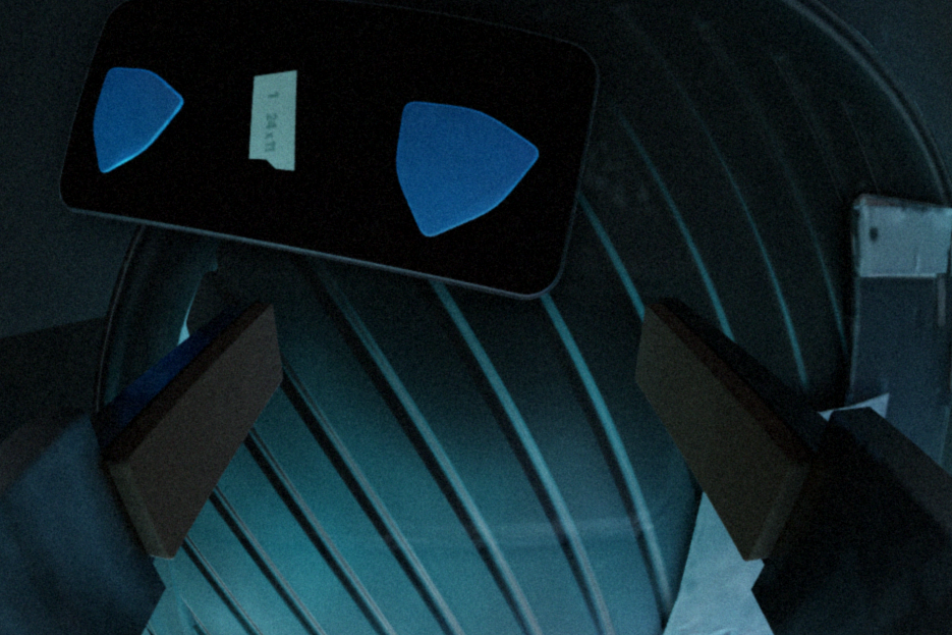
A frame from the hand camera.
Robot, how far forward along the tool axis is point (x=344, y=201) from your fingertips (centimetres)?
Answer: 3.3 cm
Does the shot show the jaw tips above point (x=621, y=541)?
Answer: yes
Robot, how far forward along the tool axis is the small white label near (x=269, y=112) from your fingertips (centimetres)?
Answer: 3.7 cm
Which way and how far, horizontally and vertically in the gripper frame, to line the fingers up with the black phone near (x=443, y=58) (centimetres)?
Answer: 0.4 cm left and 5.3 cm up
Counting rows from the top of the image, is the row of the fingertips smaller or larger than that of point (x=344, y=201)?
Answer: larger
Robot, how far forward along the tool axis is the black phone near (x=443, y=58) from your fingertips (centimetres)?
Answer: 4.2 cm
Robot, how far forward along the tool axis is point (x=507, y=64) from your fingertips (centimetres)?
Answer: 4.2 cm
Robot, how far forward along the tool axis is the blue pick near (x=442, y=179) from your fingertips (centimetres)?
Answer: 3.2 cm
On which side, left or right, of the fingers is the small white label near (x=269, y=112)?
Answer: left
